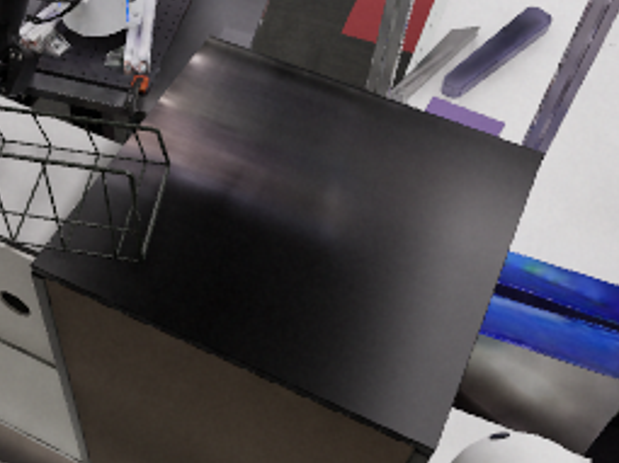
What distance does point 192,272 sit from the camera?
60.0 cm

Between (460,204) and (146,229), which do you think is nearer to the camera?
(146,229)

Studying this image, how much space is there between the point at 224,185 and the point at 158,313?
12.5 centimetres

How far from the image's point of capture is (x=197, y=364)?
597 mm

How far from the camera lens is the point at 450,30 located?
7.723ft

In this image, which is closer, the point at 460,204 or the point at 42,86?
the point at 460,204

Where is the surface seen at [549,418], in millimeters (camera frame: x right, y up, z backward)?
(434, -341, -1611)

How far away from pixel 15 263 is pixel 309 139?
0.25 metres

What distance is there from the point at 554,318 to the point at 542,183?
2.082 feet

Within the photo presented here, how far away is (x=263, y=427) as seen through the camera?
2.062ft

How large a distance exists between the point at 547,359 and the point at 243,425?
0.97 m

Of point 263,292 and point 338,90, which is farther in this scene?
point 338,90

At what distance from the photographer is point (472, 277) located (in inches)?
24.61

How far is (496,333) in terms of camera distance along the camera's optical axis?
150.5 cm

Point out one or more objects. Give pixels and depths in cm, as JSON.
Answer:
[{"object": "thin grey bar", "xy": [443, 52], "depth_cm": 229.5}, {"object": "dark purple bar", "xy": [537, 20], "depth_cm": 240.3}]

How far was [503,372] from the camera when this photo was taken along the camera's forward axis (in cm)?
155.6

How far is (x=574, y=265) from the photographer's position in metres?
1.96

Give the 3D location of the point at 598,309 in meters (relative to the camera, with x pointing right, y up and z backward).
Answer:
(0.504, -0.137, -1.562)
